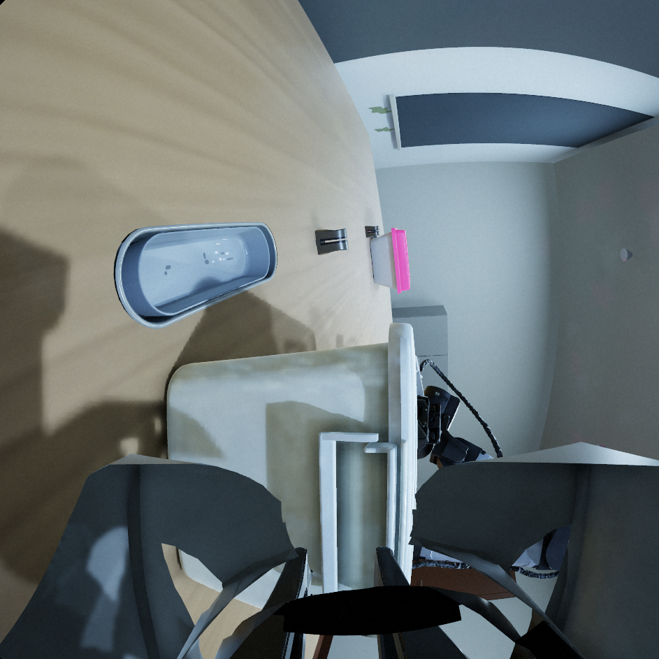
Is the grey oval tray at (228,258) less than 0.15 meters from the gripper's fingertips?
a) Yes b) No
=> b) No
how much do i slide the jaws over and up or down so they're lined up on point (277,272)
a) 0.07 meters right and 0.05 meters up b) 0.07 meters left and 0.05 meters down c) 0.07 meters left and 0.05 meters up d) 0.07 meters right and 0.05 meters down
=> c) 0.07 meters left and 0.05 meters up
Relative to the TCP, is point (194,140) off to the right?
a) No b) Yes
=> a) No
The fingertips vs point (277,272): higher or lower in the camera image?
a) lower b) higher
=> a) lower
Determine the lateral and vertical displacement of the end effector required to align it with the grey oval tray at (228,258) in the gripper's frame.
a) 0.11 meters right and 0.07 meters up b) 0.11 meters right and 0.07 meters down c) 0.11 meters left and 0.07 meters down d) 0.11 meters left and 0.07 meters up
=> d) 0.11 meters left and 0.07 meters up
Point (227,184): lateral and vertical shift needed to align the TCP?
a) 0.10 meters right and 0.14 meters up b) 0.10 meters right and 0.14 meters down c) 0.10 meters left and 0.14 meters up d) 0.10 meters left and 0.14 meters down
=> c) 0.10 meters left and 0.14 meters up
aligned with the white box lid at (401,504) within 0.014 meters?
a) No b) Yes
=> a) No
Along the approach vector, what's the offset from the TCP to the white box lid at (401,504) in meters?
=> 0.02 meters
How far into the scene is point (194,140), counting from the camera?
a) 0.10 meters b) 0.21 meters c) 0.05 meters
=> b) 0.21 meters
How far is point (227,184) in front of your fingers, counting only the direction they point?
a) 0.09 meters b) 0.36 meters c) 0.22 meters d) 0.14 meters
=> c) 0.22 meters
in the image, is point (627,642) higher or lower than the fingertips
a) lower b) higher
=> a) lower
